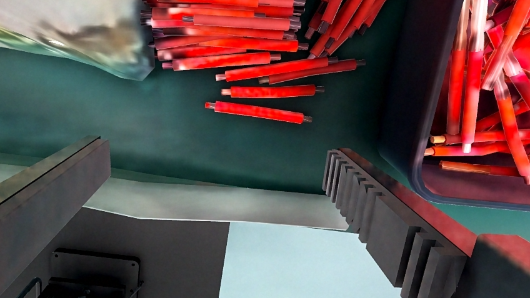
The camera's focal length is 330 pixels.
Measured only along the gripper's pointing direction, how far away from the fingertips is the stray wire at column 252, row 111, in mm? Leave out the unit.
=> 67
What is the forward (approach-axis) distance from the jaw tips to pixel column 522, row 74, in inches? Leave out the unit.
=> 1.3
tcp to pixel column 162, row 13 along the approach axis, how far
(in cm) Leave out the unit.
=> 5.4
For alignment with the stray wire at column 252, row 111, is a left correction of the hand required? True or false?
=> false
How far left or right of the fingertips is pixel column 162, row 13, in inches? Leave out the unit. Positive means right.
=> -0.9
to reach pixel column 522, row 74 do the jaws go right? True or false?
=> true
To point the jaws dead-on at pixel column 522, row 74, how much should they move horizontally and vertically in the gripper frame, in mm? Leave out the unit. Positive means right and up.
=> 113, 24
